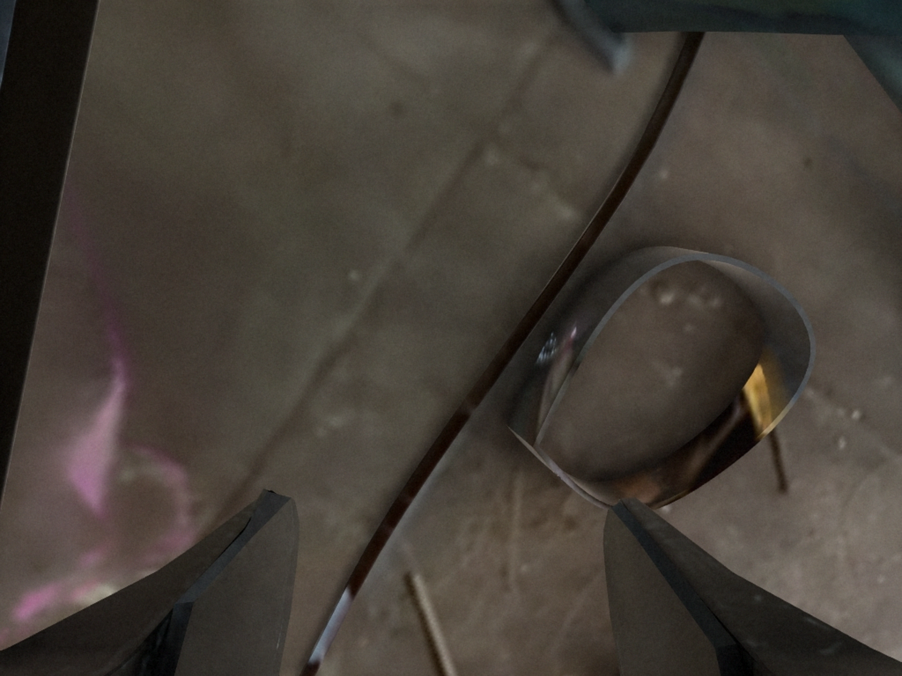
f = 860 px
### Do I correct left or right to get aligned with point (670,106)?
right

### what's the side-to-side gap from the fingers to point (697,446)
Report lengths in centimeters. Number only. Positive means left.
-11.4

### In this image, how far are the gripper's fingertips from point (18,407)? Report lengths in centimeters. Number only.
7.7

